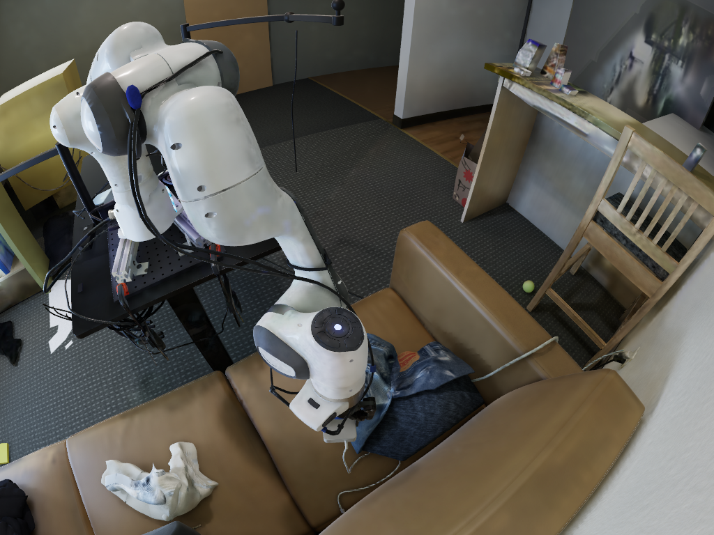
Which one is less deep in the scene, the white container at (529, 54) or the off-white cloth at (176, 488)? off-white cloth
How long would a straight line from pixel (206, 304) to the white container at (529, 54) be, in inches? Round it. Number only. 78
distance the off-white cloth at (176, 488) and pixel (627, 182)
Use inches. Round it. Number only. 87
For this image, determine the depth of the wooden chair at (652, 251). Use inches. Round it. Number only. 37
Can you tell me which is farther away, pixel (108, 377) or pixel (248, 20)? pixel (108, 377)
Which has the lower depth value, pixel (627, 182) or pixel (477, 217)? pixel (627, 182)
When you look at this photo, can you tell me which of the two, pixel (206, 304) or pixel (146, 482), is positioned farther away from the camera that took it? pixel (206, 304)
